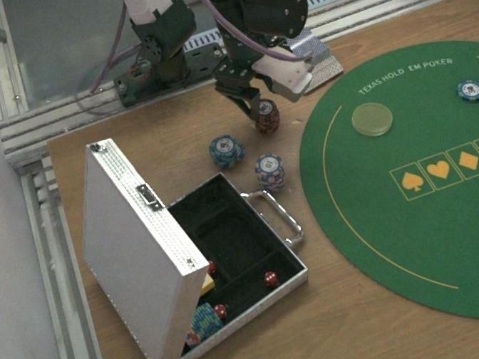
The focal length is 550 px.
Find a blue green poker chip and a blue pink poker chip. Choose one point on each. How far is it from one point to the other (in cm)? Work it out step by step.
Blue green poker chip: pixel (225, 149), depth ≈ 82.8 cm
Blue pink poker chip: pixel (275, 164), depth ≈ 79.5 cm
Difference in the image plane ≈ 7.6 cm
Depth difference = 82.8 − 79.5 = 3.3 cm
Total distance = √(difference in the image plane² + depth difference²) = √(7.6² + 3.3²) = 8.3 cm
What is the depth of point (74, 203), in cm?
85.3
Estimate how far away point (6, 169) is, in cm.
89.5
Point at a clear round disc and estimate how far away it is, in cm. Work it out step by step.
Location: (373, 125)
Opposite edges: (352, 119), (392, 119)
Span in the image = 392 − 352 = 40 px
Physical span ≈ 6.1 cm
Depth = focal length × physical span ÷ span in the image = 550 × 6.1 ÷ 40 = 83.9 cm
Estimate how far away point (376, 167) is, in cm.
81.3
